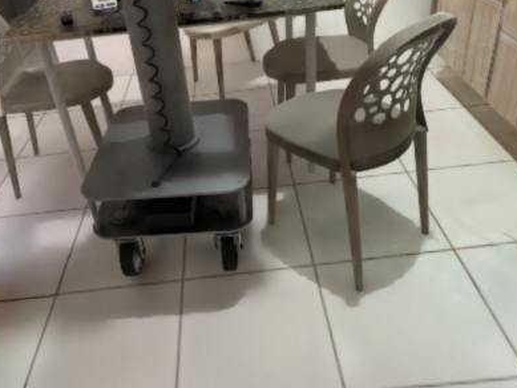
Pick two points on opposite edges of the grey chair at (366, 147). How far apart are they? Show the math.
Actual size ≈ 54.6 cm
Opposite edges: (265, 134), (426, 155)
Size in the image = √((426 - 265)² + (155 - 134)²) = 162 px
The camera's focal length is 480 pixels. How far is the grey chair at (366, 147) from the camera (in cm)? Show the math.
Distance from the camera = focal length · actual size / size in the image = 480 · 54.6 / 162 = 161.8 cm
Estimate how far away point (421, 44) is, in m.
1.26
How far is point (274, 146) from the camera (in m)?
1.68
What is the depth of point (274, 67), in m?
2.08
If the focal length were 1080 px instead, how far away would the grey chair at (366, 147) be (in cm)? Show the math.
Distance from the camera = focal length · actual size / size in the image = 1080 · 54.6 / 162 = 364.0 cm
